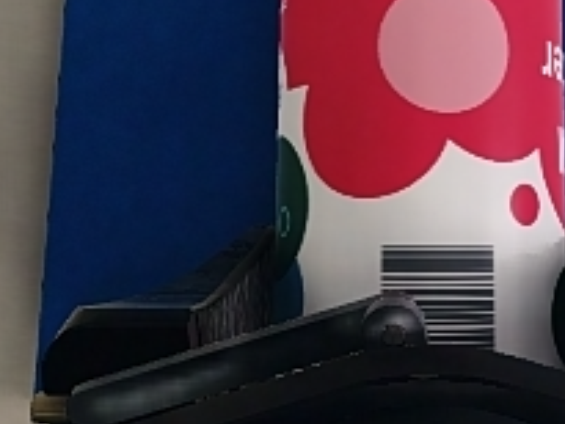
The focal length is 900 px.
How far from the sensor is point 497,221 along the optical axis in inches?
6.52

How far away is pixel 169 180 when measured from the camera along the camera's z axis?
0.242 metres

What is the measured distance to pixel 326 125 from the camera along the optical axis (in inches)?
6.83

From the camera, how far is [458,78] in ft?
0.541

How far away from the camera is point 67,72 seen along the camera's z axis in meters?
0.246

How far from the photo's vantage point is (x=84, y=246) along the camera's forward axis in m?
0.244

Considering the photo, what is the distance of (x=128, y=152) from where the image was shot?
9.58 inches

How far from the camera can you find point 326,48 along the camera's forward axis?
0.174m
